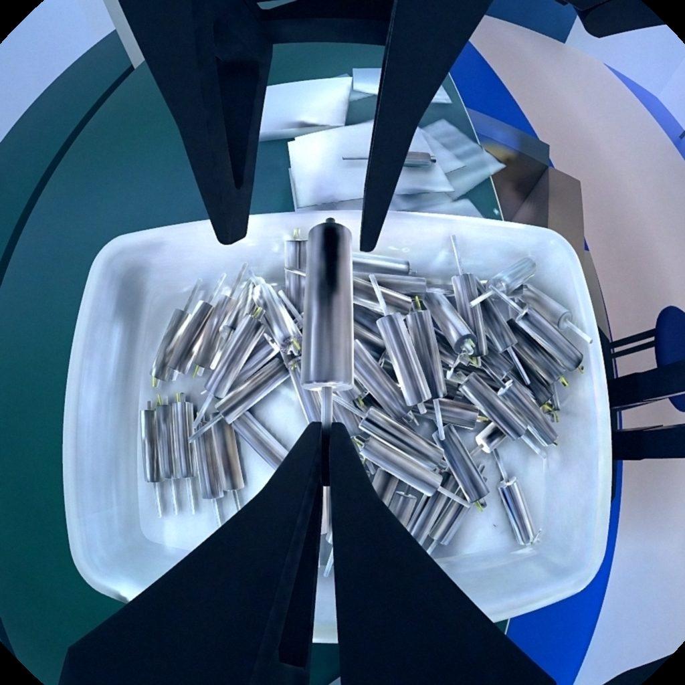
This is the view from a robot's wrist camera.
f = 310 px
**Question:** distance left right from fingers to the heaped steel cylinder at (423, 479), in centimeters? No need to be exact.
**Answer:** Measured sideways from the fingers, the position of the heaped steel cylinder at (423, 479) is 5cm to the right.

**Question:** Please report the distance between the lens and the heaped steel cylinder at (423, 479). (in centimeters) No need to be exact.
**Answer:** The depth of the heaped steel cylinder at (423, 479) is 16cm.

